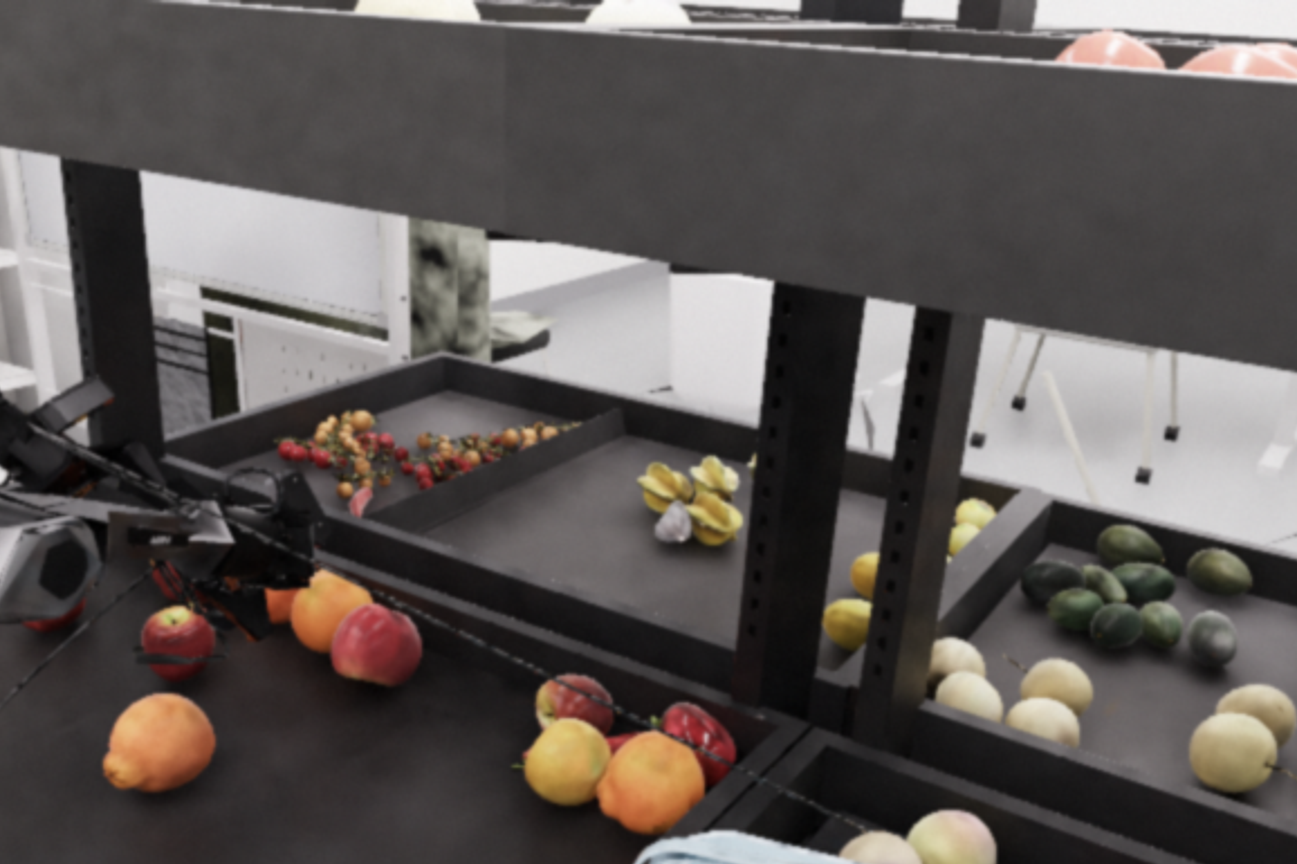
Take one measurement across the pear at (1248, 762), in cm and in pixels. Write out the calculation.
Real size ≈ 7.3 cm
Edges: (1248, 716), (1248, 789)
Size in pixels = 789 - 716 = 73 px
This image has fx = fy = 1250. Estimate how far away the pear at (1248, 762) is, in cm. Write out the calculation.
Distance = focal length * real size / size in pixels = 1250 * 7.3 / 73 = 125.0 cm
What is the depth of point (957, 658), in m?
1.392
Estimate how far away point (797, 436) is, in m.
1.188
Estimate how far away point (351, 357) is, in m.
2.468
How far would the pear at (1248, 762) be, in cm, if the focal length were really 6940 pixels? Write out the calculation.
Distance = focal length * real size / size in pixels = 6940 * 7.3 / 73 = 694.0 cm
